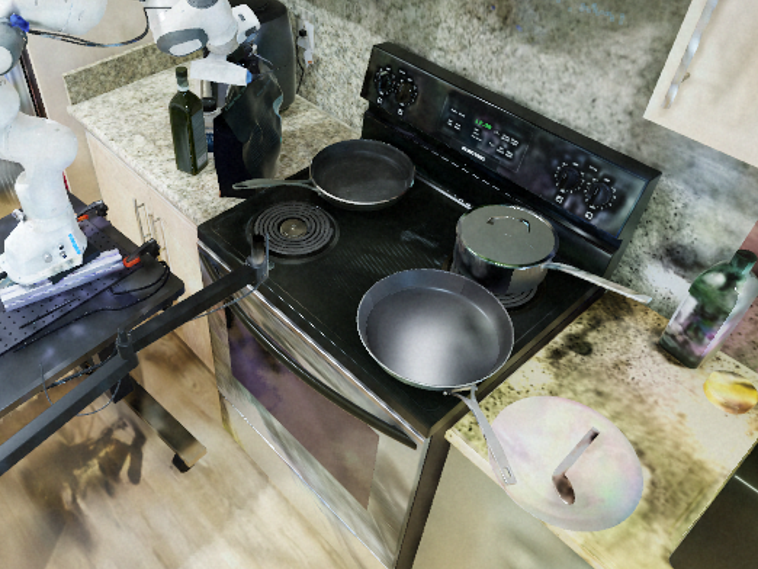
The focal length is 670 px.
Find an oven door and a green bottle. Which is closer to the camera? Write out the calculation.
Oven door: at (299, 391), depth ≈ 163.7 cm
Green bottle: at (697, 327), depth ≈ 135.0 cm
Comparison: 135.0 < 163.7
Closer to the camera: green bottle
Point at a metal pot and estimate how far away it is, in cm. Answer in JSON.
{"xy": [494, 280], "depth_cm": 145.1}
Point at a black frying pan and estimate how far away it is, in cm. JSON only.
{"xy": [449, 330], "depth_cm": 141.0}
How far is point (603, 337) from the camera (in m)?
1.473
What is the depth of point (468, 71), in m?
1.622
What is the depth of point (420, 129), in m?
1.696
